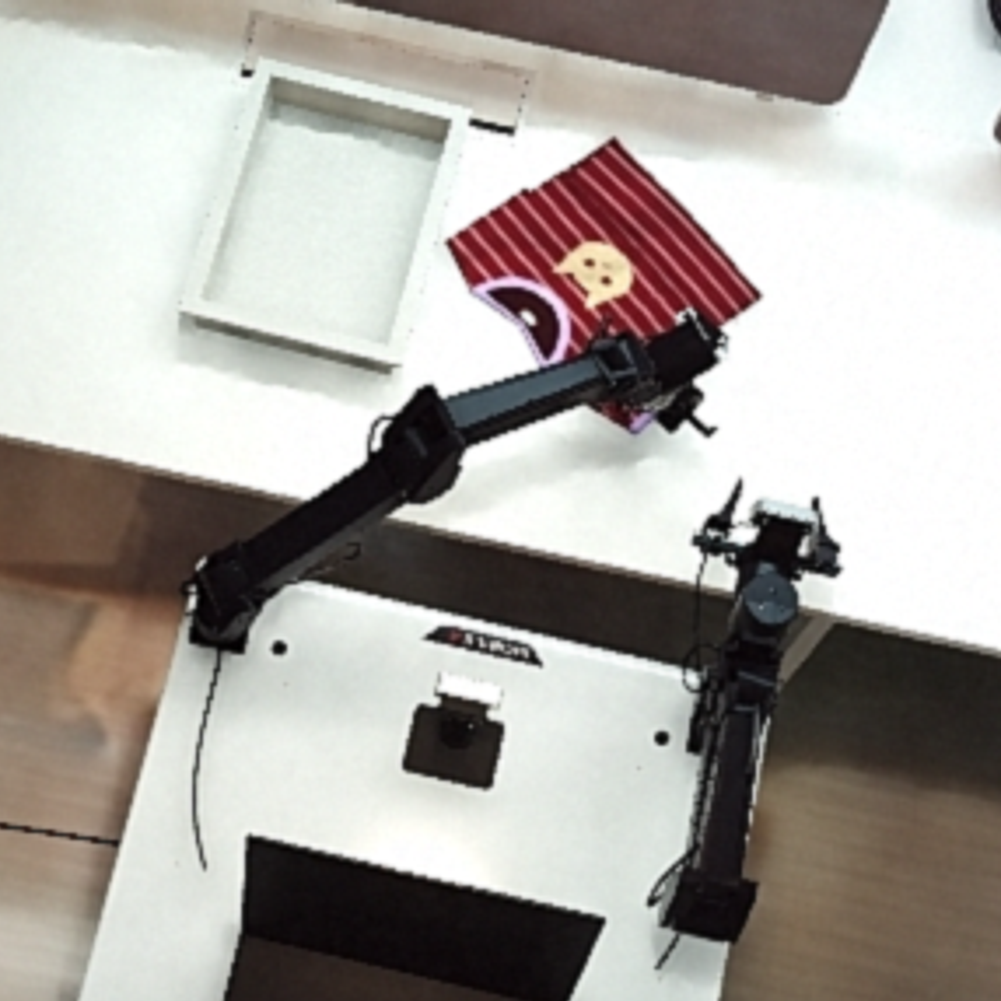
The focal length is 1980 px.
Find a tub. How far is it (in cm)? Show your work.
Location: (316, 264)
Opposite edges: (286, 349), (361, 81)
Span in pixels = √((361 − 286)² + (349 − 81)²) = 278 px
Real span ≈ 37.0 cm
Depth = focal length × real span ÷ span in pixels = 1980 × 37.0 ÷ 278 = 263.5 cm
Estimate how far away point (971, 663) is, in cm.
319.9
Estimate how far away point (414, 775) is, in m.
2.34
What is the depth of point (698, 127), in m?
2.61
